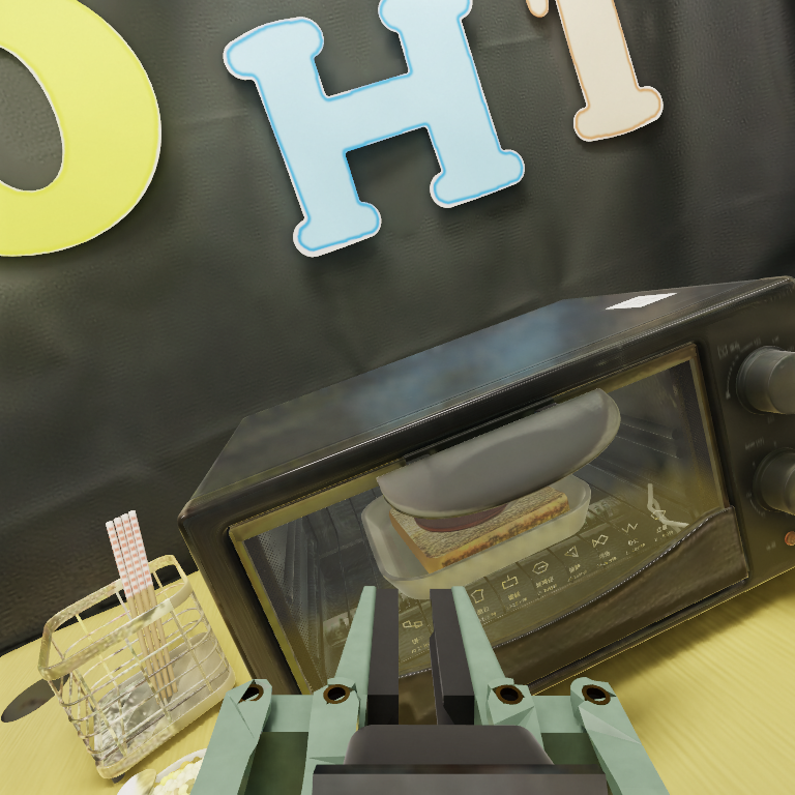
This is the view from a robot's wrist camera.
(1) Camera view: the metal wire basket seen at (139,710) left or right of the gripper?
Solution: left
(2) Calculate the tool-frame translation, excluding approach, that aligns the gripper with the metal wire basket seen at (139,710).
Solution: 21.6 cm to the left, 20.3 cm down
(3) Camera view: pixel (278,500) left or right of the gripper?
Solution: left
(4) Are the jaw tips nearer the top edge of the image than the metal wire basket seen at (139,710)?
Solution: yes
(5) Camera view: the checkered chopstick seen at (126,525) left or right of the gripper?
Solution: left
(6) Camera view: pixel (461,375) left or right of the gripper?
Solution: right
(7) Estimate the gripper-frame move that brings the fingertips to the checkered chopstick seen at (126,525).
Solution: 25.6 cm to the left, 7.4 cm down, 26.7 cm forward
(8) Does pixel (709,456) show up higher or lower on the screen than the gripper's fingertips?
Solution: higher
